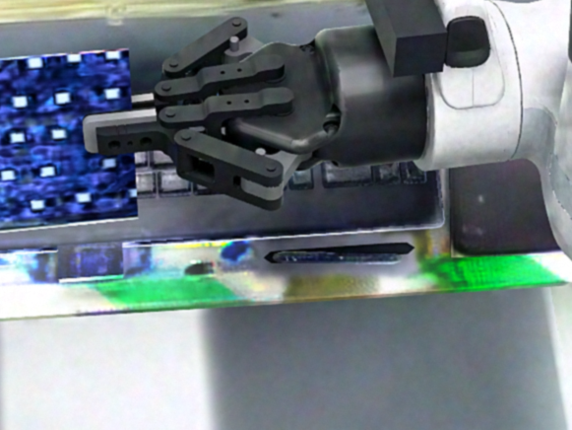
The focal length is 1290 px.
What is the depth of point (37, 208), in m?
0.700
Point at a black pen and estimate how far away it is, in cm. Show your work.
Pixel: (385, 252)
Edge pixels: (268, 253), (409, 253)
Span in pixels = 409 - 268 = 141 px
True span ≈ 9.9 cm
Distance from the camera = focal length × true span / span in pixels = 1290 × 9.9 / 141 = 90.6 cm
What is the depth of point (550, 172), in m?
0.647
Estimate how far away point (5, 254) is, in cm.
86.2
